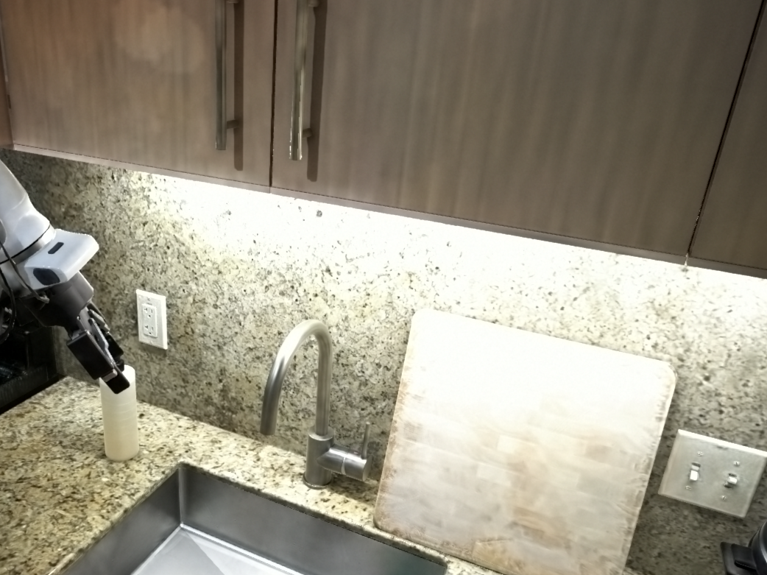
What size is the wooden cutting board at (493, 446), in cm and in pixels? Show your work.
True size ≈ 37.6 cm
Edge pixels: (393, 418), (646, 489)
Size in pixels = sqrt((646 - 393)^2 + (489 - 418)^2) = 263 px
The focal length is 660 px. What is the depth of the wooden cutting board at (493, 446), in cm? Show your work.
Distance = focal length * true size / size in pixels = 660 * 37.6 / 263 = 94.4 cm
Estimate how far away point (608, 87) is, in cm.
58.3
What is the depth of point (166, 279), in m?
1.266
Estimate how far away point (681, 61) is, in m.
0.554
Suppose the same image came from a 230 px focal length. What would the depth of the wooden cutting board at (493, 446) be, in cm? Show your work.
Distance = focal length * true size / size in pixels = 230 * 37.6 / 263 = 32.9 cm
